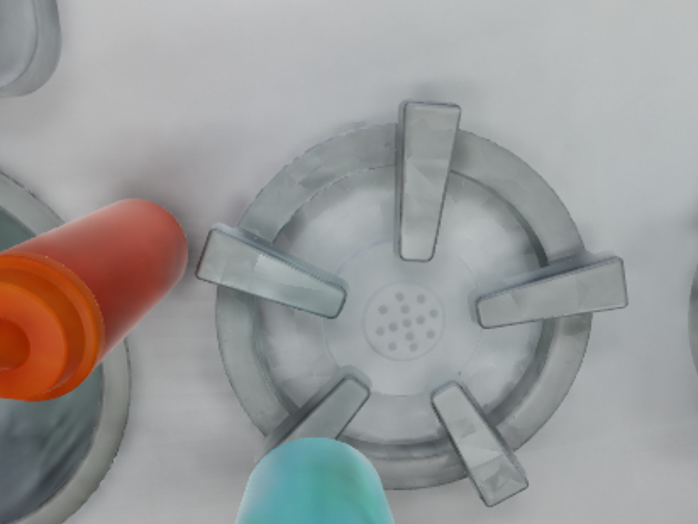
### I want to know how far the red ketchup bottle near column 110, row 282 is from the camera.
0.152 m

### I want to know how far point column 458, row 463 is from the camera.
0.226 m

### I want to know how far point column 644, row 192 is from the camera.
0.224 m

### I want to know how far point column 546, row 277 is from the camera.
0.202 m

